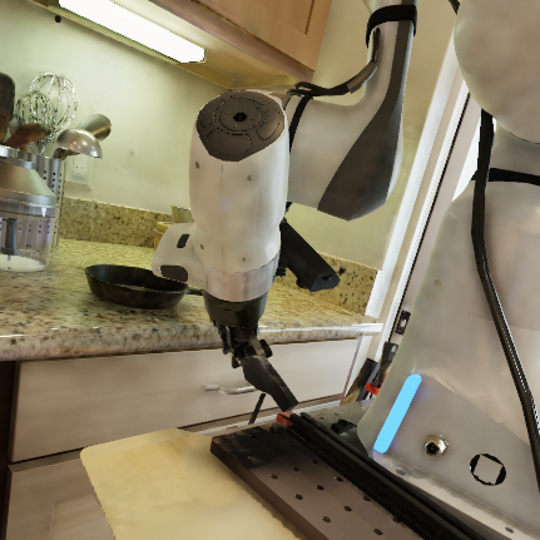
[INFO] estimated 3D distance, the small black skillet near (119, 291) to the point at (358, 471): 39.7 cm.
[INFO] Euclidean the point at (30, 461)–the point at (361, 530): 42.1 cm.
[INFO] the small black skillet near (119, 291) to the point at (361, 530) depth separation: 30.4 cm.
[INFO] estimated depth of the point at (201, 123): 35.8 cm.
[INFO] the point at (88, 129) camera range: 94.2 cm.
